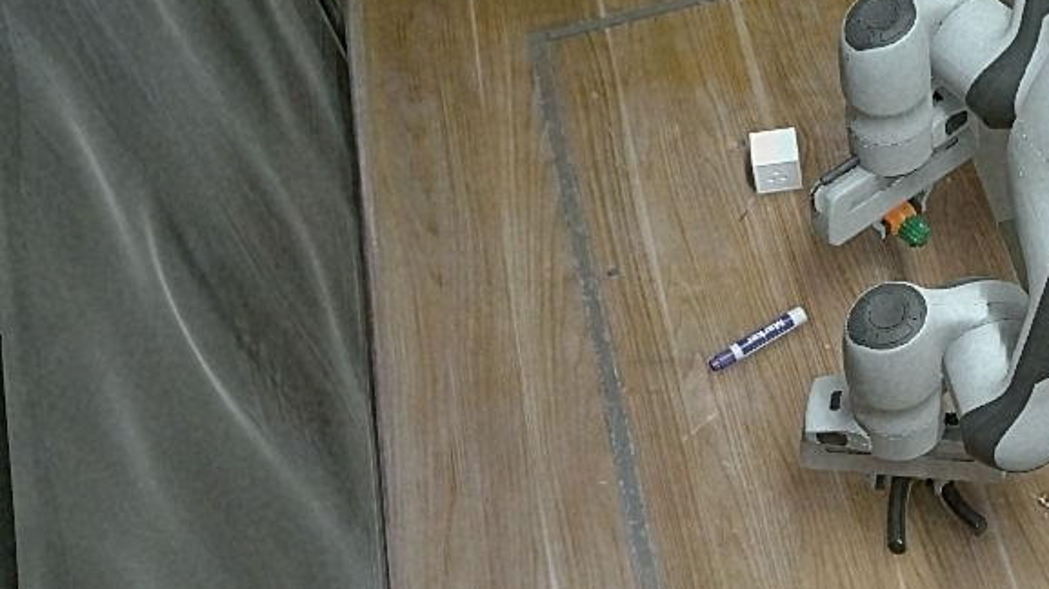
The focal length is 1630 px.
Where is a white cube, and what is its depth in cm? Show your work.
Pixel: (782, 175)
Edges: (771, 131), (779, 190)
Apparent size = √((779 - 771)² + (190 - 131)²) = 60 px
Real size ≈ 7.0 cm
Depth = focal length × real size / apparent size = 1630 × 7.0 / 60 = 190.2 cm
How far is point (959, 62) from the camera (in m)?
1.547
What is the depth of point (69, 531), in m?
0.812
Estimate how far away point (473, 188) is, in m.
2.012
